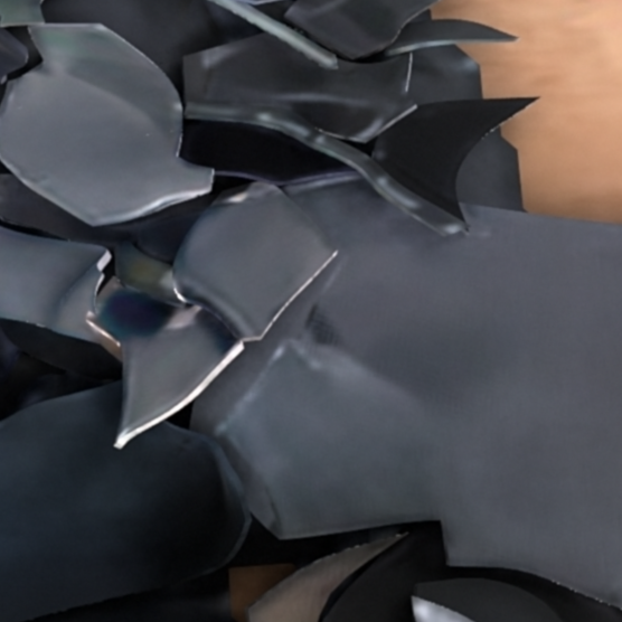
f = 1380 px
In this image, the depth of the surface at (x=182, y=184) is roughly 246 millimeters.
From the viewpoint of this photo, the surface at (x=347, y=615) is 252 millimeters away.
In this image, the depth of the surface at (x=316, y=90) is roughly 258 millimeters.
Seen from the camera, of the surface at (x=357, y=30) and the surface at (x=414, y=604) the further one is the surface at (x=357, y=30).
From where the picture was taken, the surface at (x=609, y=377) is about 265 millimeters away.
